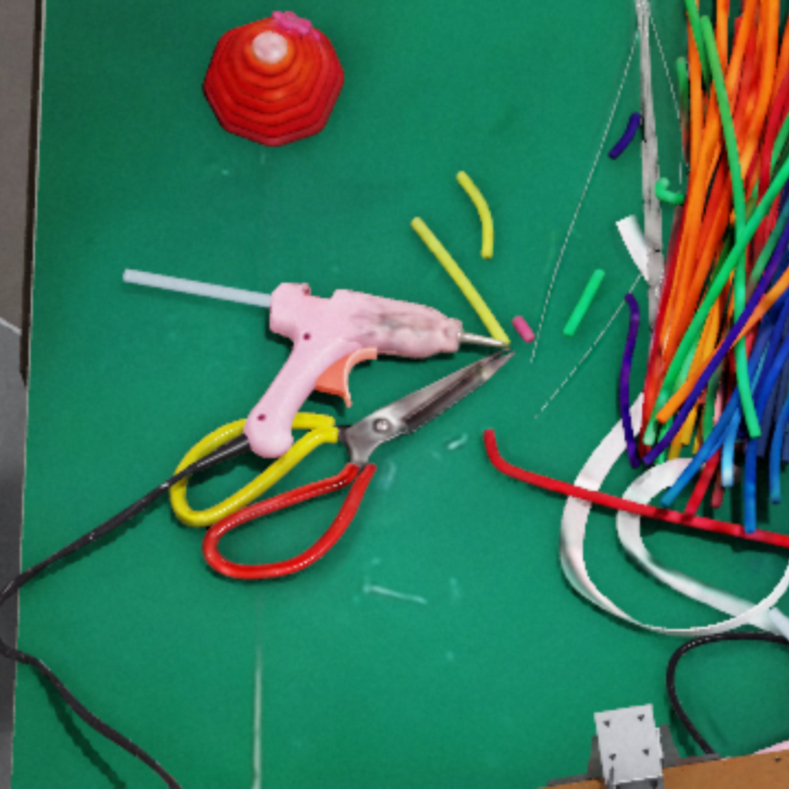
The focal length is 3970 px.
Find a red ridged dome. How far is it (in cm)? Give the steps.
Position in the image: (299, 64)
Endpoints: (210, 108), (337, 55)
Span in pixels = √((337 − 210)² + (108 − 55)²) = 138 px
True span ≈ 7.9 cm
Depth = focal length × true span / span in pixels = 3970 × 7.9 / 138 = 227.3 cm
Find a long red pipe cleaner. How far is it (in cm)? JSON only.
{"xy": [487, 439], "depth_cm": 217.0}
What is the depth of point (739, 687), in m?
2.11
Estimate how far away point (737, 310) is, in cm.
215.5
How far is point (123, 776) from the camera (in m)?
2.09
